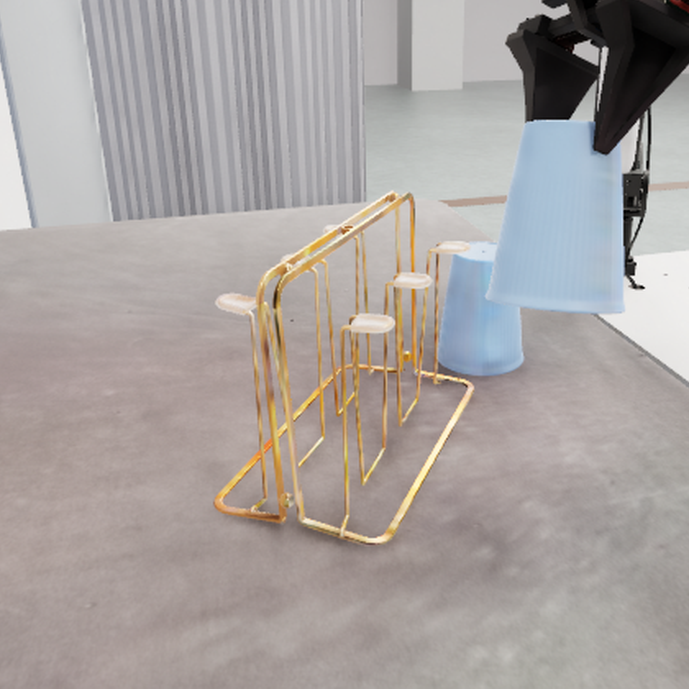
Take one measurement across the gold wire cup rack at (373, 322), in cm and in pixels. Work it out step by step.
True size ≈ 21.3 cm
Edges: (342, 539), (345, 221)
Apparent size = sqrt((345 - 342)^2 + (539 - 221)^2) = 318 px
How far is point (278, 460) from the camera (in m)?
0.485
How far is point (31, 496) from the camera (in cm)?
53.5
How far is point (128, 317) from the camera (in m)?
0.826
